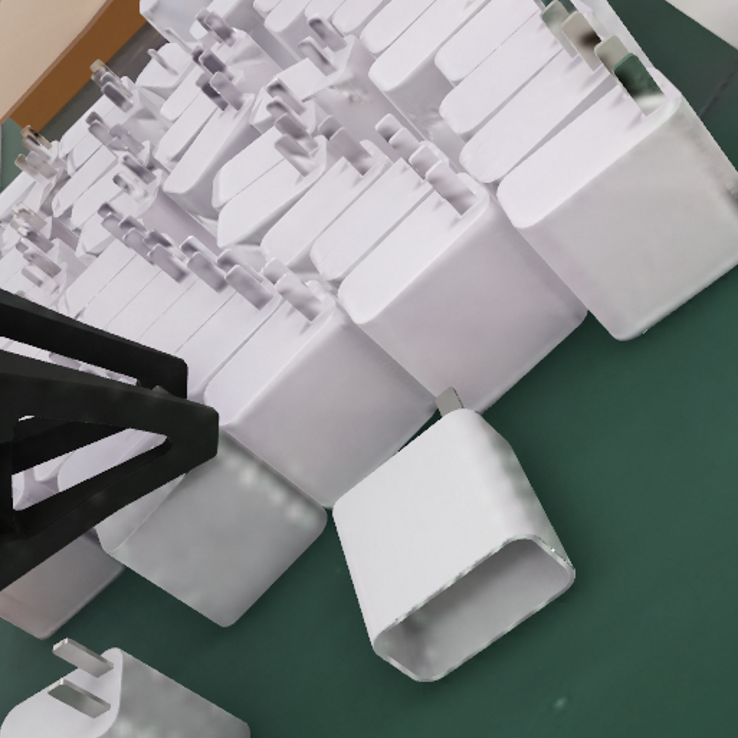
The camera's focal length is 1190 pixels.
The white charger casing at [410, 547] measures 2.1 in across.
The width across the white block at [613, 215] works out to 2.0 in.
Seen from the camera, the white block at [613, 215] lies at a depth of 11.9 in.
